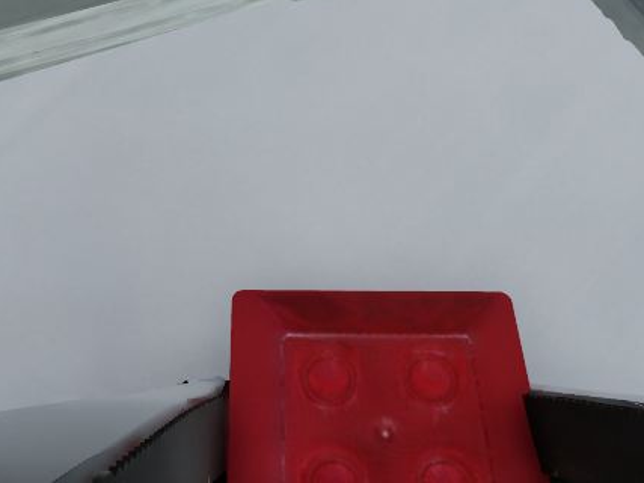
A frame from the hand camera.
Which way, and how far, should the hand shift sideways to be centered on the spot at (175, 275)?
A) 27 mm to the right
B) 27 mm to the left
B

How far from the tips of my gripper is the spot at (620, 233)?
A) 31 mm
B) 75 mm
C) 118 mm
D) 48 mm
B

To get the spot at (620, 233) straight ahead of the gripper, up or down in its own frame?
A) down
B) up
B

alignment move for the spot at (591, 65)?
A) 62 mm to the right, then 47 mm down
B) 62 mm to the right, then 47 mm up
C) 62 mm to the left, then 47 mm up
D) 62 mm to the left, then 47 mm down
B

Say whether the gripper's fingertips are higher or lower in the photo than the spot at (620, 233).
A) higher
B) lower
B

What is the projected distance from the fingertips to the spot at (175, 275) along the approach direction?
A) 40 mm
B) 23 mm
A

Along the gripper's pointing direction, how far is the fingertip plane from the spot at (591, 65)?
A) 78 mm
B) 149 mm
A

